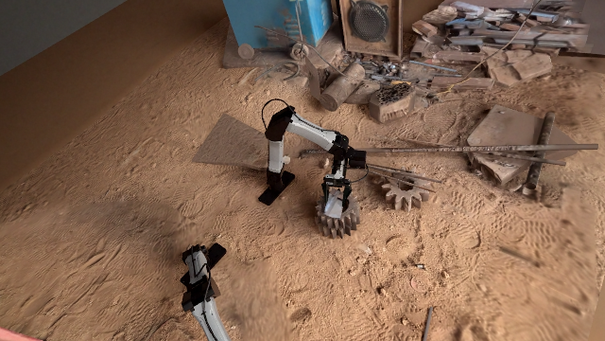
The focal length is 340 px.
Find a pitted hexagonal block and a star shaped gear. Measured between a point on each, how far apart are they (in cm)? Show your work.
Pitted hexagonal block: at (394, 101), depth ~ 161.2 cm
Star shaped gear: at (397, 198), depth ~ 134.2 cm
Offset in the image plane ~ 44.0 cm
Depth offset = 161.2 - 134.2 = 27.0 cm
Straight-line distance = sqrt(offset in the image plane**2 + depth offset**2) = sqrt(44.0**2 + 27.0**2) = 51.6 cm
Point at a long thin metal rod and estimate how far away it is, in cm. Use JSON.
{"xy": [390, 150], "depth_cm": 150.8}
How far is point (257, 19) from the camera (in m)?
1.905
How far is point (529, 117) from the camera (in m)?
1.466
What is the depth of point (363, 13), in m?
1.788
